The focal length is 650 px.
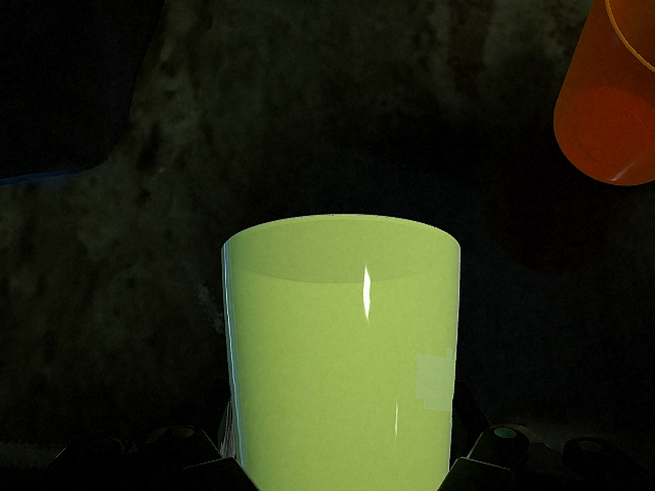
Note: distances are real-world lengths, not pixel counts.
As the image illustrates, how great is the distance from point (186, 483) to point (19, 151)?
0.200 metres

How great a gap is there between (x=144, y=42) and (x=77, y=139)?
58 millimetres

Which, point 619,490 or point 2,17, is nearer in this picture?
point 619,490

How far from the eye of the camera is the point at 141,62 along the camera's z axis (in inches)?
12.06

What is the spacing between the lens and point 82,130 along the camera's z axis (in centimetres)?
27.9

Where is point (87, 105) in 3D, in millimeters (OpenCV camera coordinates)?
(-102, -60, 276)

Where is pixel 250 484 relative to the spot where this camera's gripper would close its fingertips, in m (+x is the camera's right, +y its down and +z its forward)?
(-0.020, -0.003, -0.080)

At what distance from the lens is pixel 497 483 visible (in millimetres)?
129

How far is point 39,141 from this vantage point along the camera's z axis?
0.276m

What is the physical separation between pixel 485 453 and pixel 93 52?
0.725ft

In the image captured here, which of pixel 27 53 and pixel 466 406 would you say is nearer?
pixel 466 406

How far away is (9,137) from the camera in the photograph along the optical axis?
0.902 ft

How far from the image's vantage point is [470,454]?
14.8cm

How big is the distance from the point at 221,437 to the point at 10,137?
0.581ft

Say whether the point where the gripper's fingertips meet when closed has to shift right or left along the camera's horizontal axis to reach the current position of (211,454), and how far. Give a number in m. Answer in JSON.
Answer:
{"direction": "left", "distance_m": 0.031}

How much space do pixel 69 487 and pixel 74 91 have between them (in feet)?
0.615

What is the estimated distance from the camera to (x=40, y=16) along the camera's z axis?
290 mm

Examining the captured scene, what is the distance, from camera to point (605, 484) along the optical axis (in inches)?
5.43

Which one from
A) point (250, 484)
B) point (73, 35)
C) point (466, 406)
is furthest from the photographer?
point (73, 35)

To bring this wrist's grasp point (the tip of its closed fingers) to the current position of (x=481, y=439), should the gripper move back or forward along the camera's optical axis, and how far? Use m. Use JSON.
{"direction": "back", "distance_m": 0.053}

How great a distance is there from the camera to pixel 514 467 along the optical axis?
0.142 metres

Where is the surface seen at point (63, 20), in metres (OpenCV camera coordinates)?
(-0.107, -0.091, 0.262)

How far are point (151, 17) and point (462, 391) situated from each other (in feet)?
0.760

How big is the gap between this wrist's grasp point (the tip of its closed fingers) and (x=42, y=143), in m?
0.171

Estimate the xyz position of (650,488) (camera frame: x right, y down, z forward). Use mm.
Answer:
(67, 50, 134)

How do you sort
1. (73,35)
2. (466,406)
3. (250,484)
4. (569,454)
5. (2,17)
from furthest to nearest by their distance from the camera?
(73,35)
(2,17)
(466,406)
(569,454)
(250,484)

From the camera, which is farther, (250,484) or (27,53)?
(27,53)
